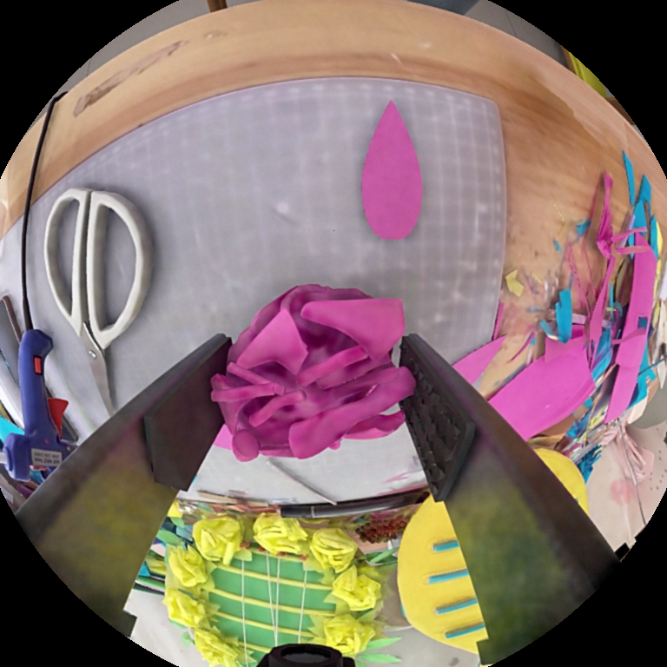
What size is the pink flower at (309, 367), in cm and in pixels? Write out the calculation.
Real size ≈ 4.3 cm
Endpoints: (296, 286), (323, 450)
Apparent size = √((323 - 296)² + (450 - 286)²) = 166 px
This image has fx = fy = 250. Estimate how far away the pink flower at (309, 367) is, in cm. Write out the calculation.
Depth = focal length × real size / apparent size = 250 × 4.3 / 166 = 6.5 cm
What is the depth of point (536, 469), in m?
0.025
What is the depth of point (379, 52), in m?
0.062
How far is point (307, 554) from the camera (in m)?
0.189
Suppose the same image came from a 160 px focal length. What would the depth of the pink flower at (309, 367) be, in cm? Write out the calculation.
Depth = focal length × real size / apparent size = 160 × 4.3 / 166 = 4.1 cm
